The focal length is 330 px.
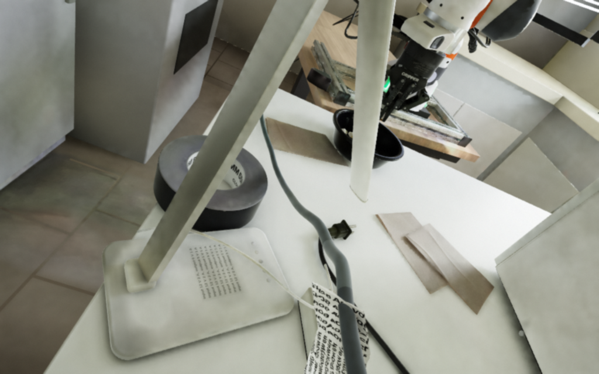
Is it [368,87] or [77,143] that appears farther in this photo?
[77,143]

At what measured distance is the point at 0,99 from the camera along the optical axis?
3.021 ft

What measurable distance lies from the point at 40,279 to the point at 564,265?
1.295 m

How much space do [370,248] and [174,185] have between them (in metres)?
0.325

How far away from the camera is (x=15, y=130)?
3.375ft

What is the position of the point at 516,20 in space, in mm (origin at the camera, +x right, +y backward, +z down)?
(390, -599, -301)

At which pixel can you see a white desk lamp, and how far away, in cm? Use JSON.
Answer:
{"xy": [171, 308], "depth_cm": 33.9}

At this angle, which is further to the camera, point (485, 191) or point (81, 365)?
point (485, 191)

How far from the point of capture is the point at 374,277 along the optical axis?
0.509 meters

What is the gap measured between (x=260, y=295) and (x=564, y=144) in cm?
205.2

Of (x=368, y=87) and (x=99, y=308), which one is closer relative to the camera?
(x=368, y=87)

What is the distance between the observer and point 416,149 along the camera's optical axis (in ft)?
3.572

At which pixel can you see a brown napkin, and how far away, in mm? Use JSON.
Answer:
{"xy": [395, 225], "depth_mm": 624}

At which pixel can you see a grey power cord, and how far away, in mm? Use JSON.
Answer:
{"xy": [345, 282], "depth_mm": 181}

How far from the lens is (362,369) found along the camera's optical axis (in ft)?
0.456

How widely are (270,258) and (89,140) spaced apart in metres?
1.362

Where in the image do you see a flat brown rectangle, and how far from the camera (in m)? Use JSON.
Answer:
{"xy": [431, 247], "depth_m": 0.621}

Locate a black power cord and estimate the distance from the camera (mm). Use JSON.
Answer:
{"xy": [376, 337], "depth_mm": 425}

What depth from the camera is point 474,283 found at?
1.959 ft

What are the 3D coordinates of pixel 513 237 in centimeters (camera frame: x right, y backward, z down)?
(51.4, -80.0, 12.2)

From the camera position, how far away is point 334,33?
1.539 metres

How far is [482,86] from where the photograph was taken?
191.1 cm
